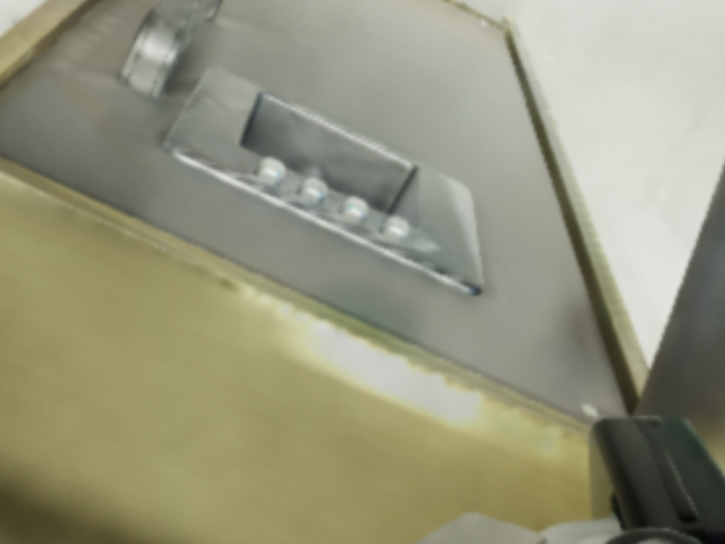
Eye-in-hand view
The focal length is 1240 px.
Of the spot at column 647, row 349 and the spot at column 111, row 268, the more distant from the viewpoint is the spot at column 647, row 349.
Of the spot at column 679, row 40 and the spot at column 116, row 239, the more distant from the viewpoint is the spot at column 679, row 40.
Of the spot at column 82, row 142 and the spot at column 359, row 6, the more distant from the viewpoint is the spot at column 359, row 6.
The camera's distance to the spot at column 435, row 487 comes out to 41.4 centimeters.
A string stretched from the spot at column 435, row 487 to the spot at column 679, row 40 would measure 78.6 centimeters.
